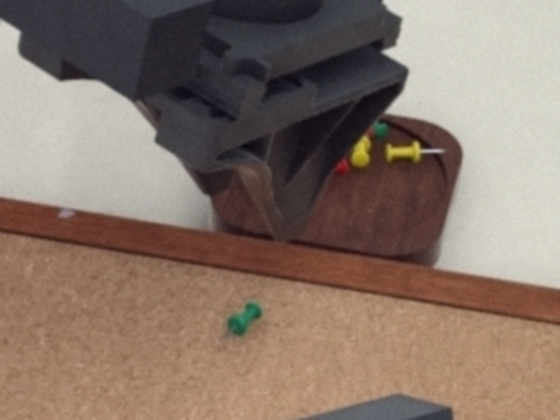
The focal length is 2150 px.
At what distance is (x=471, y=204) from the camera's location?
0.84 metres

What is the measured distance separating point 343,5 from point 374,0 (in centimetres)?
1.3

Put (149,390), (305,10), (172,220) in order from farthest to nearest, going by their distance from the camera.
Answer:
1. (172,220)
2. (149,390)
3. (305,10)

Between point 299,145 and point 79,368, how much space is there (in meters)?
0.11

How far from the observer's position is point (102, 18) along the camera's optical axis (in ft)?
1.86

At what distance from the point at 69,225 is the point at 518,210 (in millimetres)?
177

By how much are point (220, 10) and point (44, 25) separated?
74 mm

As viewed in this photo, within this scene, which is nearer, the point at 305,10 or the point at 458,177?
the point at 305,10

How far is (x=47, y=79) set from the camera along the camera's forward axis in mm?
897

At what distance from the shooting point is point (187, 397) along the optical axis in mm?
728

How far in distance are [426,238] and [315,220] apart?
0.04 metres

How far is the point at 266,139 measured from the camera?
2.156 ft

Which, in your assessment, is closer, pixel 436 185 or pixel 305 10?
pixel 305 10

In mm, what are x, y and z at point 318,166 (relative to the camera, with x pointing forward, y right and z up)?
(723, 13, 14)

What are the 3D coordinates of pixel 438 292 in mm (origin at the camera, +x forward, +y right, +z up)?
(775, 57, -30)

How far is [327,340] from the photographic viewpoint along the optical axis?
0.75 metres

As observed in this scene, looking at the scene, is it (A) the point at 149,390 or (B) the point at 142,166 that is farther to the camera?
(B) the point at 142,166

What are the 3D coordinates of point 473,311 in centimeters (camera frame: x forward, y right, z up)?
(77.0, 6.9, -3.6)

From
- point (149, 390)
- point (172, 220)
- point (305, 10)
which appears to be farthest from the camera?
point (172, 220)

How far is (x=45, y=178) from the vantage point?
0.84 metres

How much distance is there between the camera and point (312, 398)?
0.73 meters

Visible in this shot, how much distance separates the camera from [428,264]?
80.4 cm

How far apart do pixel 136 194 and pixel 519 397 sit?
18.5cm
